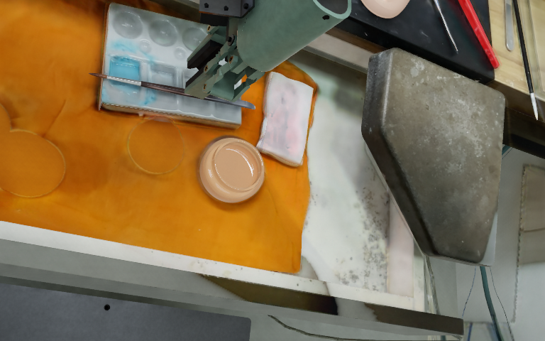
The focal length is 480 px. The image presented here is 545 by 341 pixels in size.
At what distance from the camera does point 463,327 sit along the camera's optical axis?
22.85 inches

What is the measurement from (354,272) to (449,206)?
6.02 inches

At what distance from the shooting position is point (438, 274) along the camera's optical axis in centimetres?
164.5

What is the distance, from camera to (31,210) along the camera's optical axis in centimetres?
47.6

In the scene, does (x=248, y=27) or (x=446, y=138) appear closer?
(x=248, y=27)

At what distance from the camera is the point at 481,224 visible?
570mm

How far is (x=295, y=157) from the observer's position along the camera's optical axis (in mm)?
622

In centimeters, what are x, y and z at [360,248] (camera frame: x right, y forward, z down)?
(11.7, 64.3, 10.4)

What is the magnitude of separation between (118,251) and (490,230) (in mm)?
423

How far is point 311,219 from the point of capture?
622 millimetres

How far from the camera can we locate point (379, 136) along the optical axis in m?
0.529

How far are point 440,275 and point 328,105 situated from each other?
3.824 feet

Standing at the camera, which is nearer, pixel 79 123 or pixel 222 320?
pixel 79 123

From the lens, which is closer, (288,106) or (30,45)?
(30,45)

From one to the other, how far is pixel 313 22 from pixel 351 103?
378mm

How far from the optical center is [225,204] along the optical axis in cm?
57.1

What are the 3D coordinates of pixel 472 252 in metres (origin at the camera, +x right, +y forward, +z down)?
(0.233, 0.560, 0.095)
